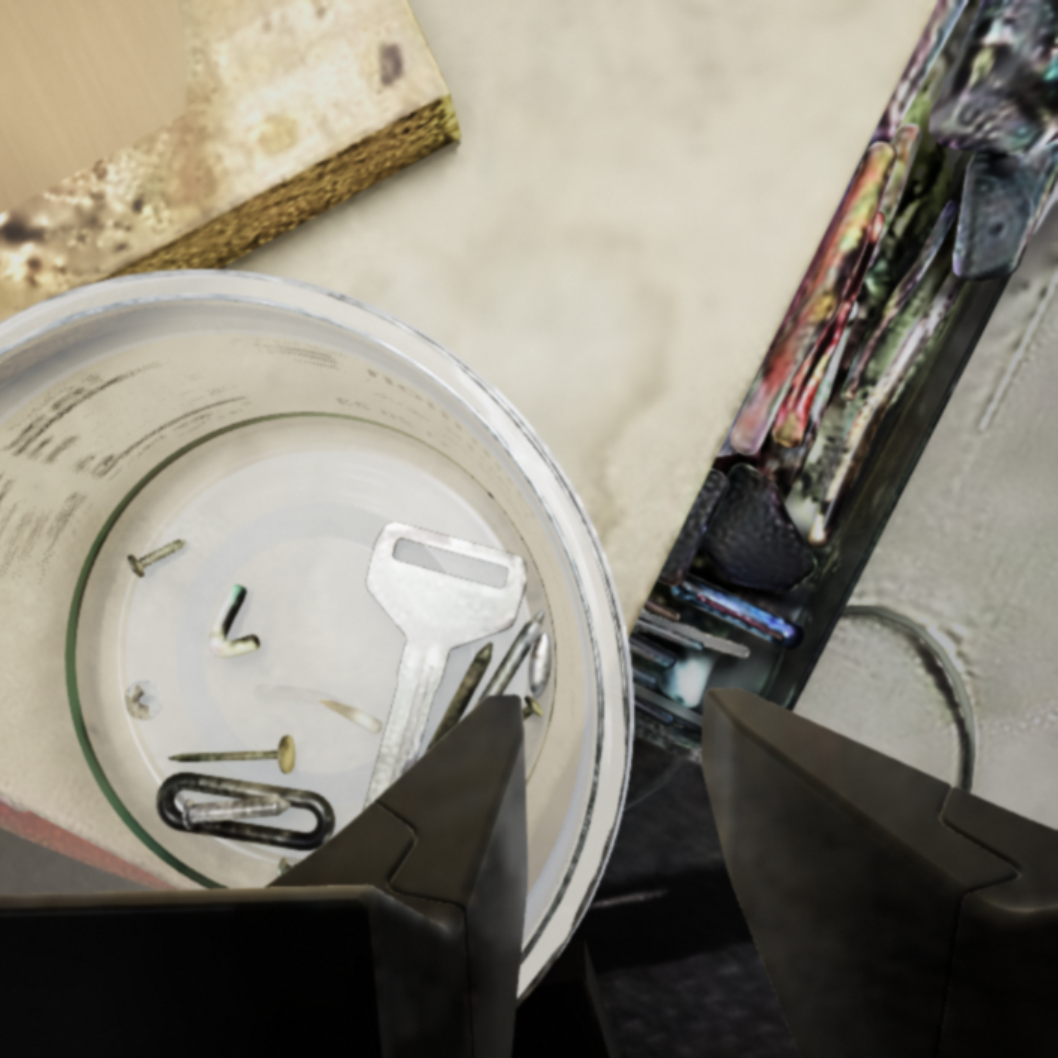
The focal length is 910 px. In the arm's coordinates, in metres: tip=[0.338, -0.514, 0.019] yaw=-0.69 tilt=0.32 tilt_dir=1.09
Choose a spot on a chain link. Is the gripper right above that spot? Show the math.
Chain link: pixel (220, 830)
Spot straight below the gripper: (608, 725)
Offset right in the picture ~ -0.076 m
Offset up in the picture ~ -0.030 m
Picture right, in the arm's axes = (cos(yaw), sin(yaw)) = (cos(-0.69), sin(-0.69)) = (0.771, -0.637)
Picture up, in the arm's axes = (-sin(yaw), cos(yaw)) = (0.637, 0.771)
Move = offset right * picture right + offset up * picture up = -0.076 * (0.771, -0.637) + (-0.030) * (0.637, 0.771) = (-0.078, 0.025) m
New position = tip + move = (0.338, -0.514) + (-0.078, 0.025) = (0.260, -0.489) m
Length of the move = sqrt((-0.078)**2 + 0.025**2) = 0.082 m
Lined up (within 0.02 m)? 0.082 >= 0.02, so no
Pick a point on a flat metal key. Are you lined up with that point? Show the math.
Flat metal key: pixel (468, 616)
Spot straight below the gripper: (608, 725)
Offset right in the picture ~ -0.025 m
Offset up in the picture ~ 0.011 m
Picture right, in the arm's axes = (cos(yaw), sin(yaw)) = (cos(-0.69), sin(-0.69)) = (0.771, -0.637)
Picture up, in the arm's axes = (-sin(yaw), cos(yaw)) = (0.637, 0.771)
Move = offset right * picture right + offset up * picture up = -0.025 * (0.771, -0.637) + 0.011 * (0.637, 0.771) = (-0.012, 0.024) m
New position = tip + move = (0.338, -0.514) + (-0.012, 0.024) = (0.326, -0.490) m
Length of the move = sqrt((-0.012)**2 + 0.024**2) = 0.027 m
Lined up (within 0.02 m)? 0.027 >= 0.02, so no
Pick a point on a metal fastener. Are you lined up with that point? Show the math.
Metal fastener: pixel (223, 809)
Spot straight below the gripper: (608, 725)
Offset right in the picture ~ -0.074 m
Offset up in the picture ~ -0.025 m
Picture right, in the arm's axes = (cos(yaw), sin(yaw)) = (cos(-0.69), sin(-0.69)) = (0.771, -0.637)
Picture up, in the arm's axes = (-sin(yaw), cos(yaw)) = (0.637, 0.771)
Move = offset right * picture right + offset up * picture up = -0.074 * (0.771, -0.637) + (-0.025) * (0.637, 0.771) = (-0.073, 0.028) m
New position = tip + move = (0.338, -0.514) + (-0.073, 0.028) = (0.265, -0.486) m
Length of the move = sqrt((-0.073)**2 + 0.028**2) = 0.078 m
Lined up (within 0.02 m)? 0.078 >= 0.02, so no
